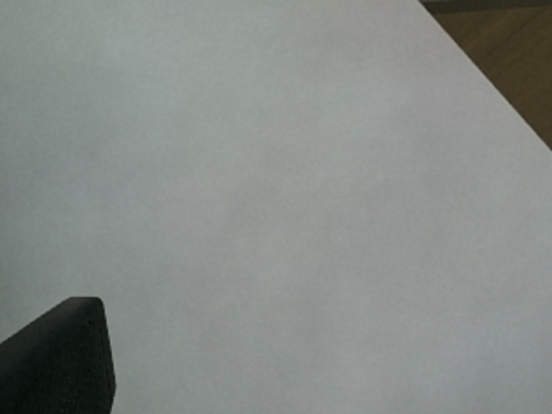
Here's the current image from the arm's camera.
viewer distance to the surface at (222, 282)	37 cm
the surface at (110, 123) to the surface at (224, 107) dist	7 cm
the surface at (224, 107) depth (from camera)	38 cm
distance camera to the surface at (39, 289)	38 cm
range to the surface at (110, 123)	39 cm
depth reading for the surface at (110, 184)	38 cm
